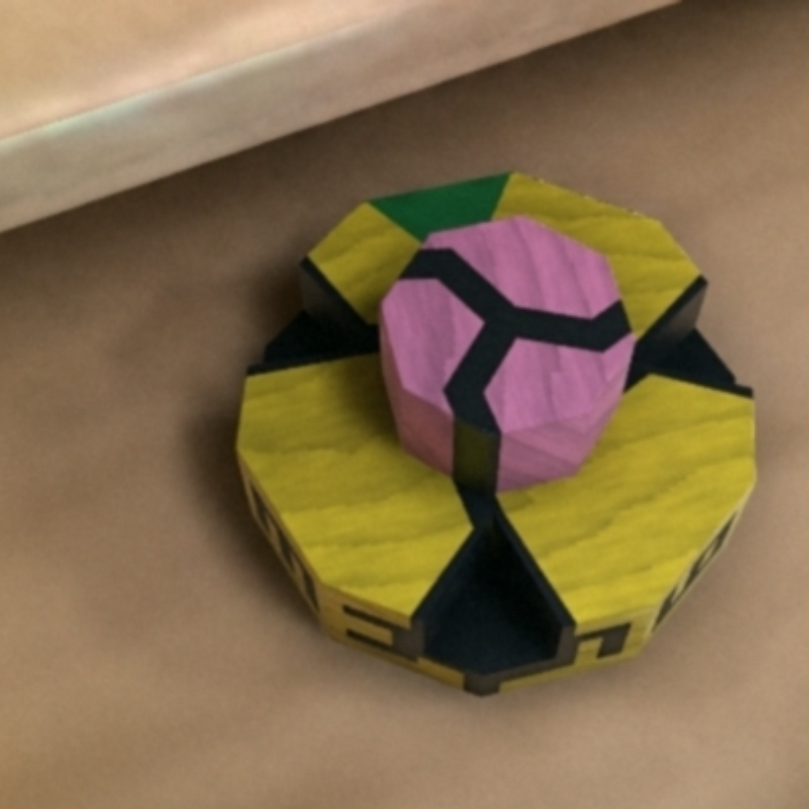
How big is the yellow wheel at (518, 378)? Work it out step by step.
Physical size ≈ 6.3 cm
Opposite edges: (407, 669), (588, 196)
Size in pixels = sqrt((588 - 407)^2 + (669 - 196)^2) = 506 px
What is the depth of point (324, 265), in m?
0.185
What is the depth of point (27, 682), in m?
0.181
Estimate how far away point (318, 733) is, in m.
0.180
